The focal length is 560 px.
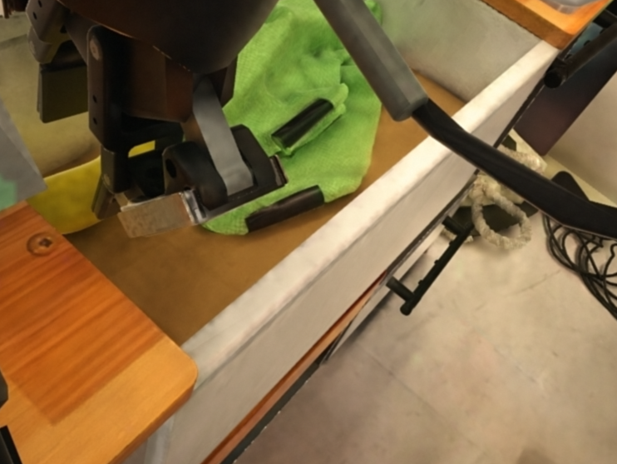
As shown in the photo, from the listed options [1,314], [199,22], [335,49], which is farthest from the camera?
[335,49]

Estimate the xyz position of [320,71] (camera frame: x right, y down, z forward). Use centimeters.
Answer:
(0.8, -10.8, 37.5)

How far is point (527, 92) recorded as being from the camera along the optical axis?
38.0 centimetres

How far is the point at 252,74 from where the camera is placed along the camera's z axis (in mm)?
306

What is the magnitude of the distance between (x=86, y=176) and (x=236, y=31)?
0.509ft

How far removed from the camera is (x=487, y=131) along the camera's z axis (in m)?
0.337

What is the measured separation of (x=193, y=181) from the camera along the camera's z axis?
0.151 m

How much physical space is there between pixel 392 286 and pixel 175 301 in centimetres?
48.7

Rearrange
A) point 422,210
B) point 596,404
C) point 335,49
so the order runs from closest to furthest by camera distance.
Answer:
1. point 422,210
2. point 335,49
3. point 596,404

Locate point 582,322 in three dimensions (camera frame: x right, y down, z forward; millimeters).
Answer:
(490, 162, 994)

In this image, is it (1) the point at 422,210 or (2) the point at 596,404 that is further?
(2) the point at 596,404

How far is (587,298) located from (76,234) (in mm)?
998

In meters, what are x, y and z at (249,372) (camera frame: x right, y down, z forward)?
(-0.023, 0.056, 0.221)

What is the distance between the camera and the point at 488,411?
0.834 metres

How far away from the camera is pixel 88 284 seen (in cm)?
16.1

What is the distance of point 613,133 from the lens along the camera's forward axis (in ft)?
4.666

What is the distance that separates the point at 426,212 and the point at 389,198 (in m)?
0.141

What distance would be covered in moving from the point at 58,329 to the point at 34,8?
10.2cm

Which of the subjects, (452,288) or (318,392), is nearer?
(318,392)

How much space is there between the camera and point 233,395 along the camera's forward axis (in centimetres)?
22.5

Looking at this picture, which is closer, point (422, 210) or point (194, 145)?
point (194, 145)

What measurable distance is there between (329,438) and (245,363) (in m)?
0.591

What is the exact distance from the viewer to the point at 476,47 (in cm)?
39.5
